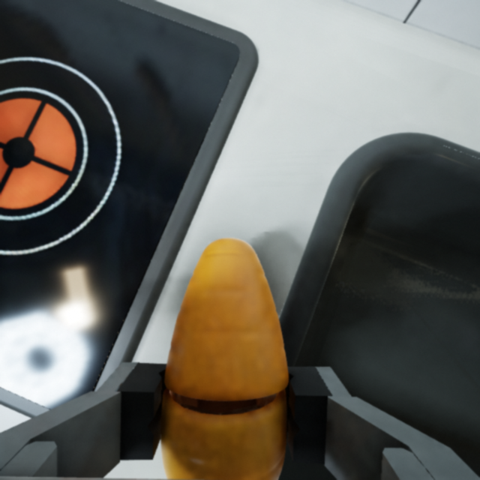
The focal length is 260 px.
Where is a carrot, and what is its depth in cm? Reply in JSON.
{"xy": [229, 351], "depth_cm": 6.4}
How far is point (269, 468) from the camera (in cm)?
6.3
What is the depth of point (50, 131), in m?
0.12
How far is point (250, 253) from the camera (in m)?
0.08
